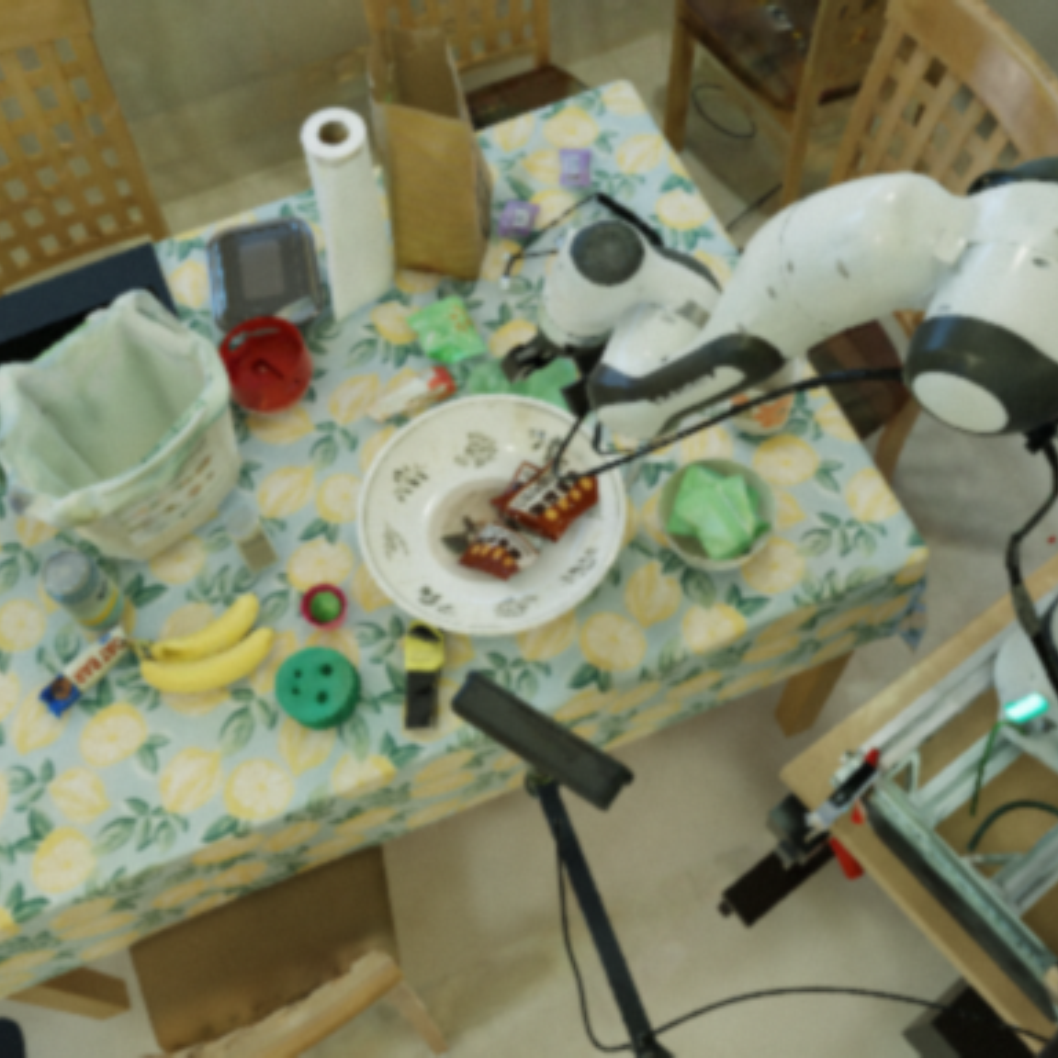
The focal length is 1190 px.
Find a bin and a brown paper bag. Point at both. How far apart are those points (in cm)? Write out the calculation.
Bin: at (108, 425), depth ≈ 149.5 cm
Brown paper bag: at (436, 230), depth ≈ 161.4 cm
Offset across the image ≈ 49.1 cm
Depth offset = 161.4 - 149.5 = 11.9 cm
Distance = √(offset across the image² + depth offset²) = √(49.1² + 11.9²) = 50.5 cm
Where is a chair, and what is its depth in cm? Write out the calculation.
Pixel: (315, 918)
Edge pixels: (154, 1033), (399, 952)
Size in pixels = √((399 - 154)² + (1033 - 952)²) = 258 px
Physical size ≈ 33.0 cm
Distance = focal length · physical size / size in pixels = 1190 · 33.0 / 258 = 152.2 cm
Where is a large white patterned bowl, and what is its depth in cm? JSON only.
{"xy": [447, 486], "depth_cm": 154.7}
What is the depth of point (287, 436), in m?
1.613
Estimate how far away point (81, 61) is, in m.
1.870
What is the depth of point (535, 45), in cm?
227.3
